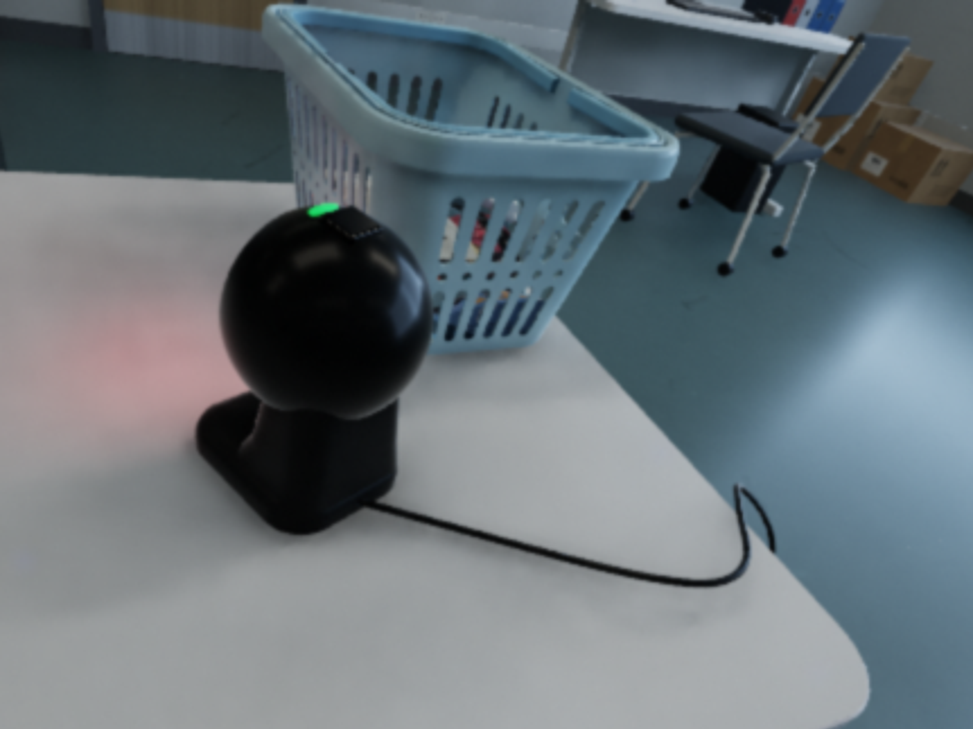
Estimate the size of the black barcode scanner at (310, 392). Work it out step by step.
Physical span ≈ 15.4 cm
Endpoints: (283, 532), (348, 205)
Span in pixels = √((348 − 283)² + (532 − 205)²) = 333 px
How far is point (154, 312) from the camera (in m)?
0.457
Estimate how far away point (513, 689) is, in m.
0.297
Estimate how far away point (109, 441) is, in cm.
36.1
